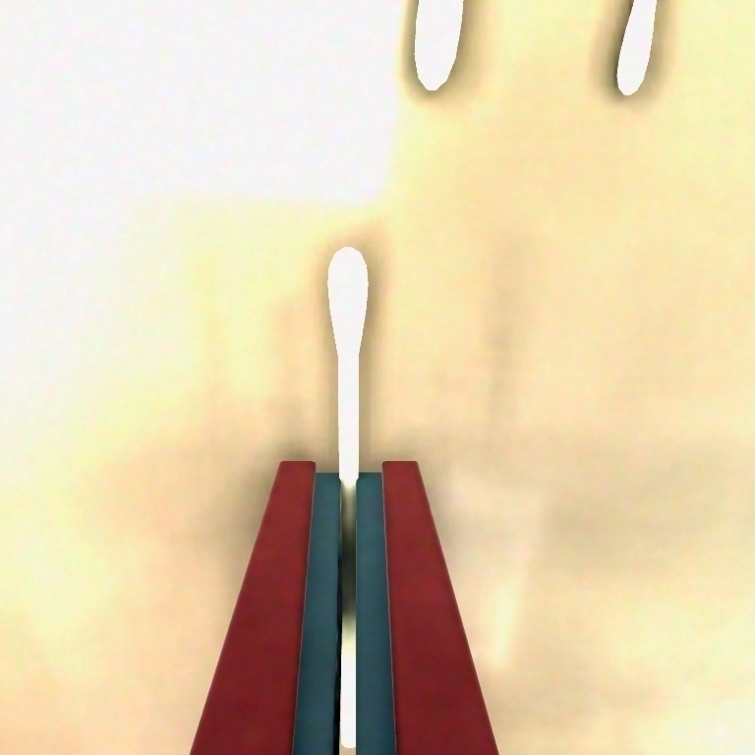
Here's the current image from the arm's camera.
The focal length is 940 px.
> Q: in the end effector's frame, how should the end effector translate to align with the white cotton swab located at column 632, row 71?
Right: 31 millimetres, up: 53 millimetres.
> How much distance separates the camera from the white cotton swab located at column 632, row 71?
Approx. 102 millimetres.
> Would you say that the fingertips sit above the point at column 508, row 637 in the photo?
Yes.
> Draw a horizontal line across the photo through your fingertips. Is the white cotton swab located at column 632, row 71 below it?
No.
